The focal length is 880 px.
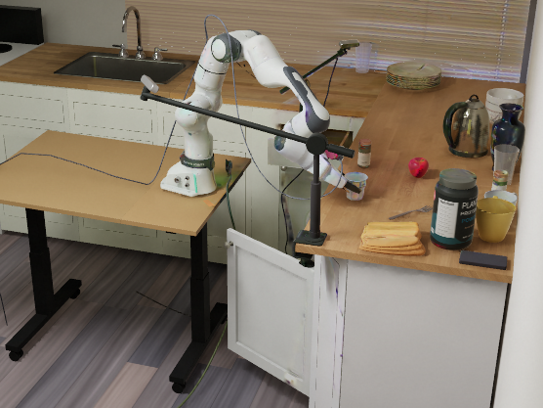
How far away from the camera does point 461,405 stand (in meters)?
2.910

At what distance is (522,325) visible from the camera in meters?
1.716

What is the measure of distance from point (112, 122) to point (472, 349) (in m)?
2.281

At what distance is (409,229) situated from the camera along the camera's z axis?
2845mm

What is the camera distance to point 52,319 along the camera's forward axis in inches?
161.77

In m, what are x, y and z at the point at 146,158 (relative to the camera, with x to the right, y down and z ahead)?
(-0.543, -0.199, 3.785)

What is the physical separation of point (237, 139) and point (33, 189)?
1.112 metres

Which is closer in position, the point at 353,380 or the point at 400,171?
the point at 353,380

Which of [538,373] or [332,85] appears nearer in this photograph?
[538,373]

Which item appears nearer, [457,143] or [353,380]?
[353,380]

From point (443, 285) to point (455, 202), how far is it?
26.0 cm

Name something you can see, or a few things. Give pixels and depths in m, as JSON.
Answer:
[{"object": "yellow cup", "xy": [494, 214], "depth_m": 2.783}, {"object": "dark blue vase", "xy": [510, 133], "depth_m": 3.267}, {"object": "white cabinet", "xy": [331, 288], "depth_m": 2.965}, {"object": "black protein powder tub", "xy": [450, 207], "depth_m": 2.731}, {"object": "white bowl", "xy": [497, 97], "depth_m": 3.859}]

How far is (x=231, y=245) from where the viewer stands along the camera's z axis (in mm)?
3464

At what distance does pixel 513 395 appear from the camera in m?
1.738

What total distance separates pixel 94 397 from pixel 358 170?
1.419 meters

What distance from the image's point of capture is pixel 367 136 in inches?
146.04

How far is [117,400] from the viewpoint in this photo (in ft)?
11.722

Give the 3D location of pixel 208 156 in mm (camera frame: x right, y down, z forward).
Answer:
(-245, -186, 3417)
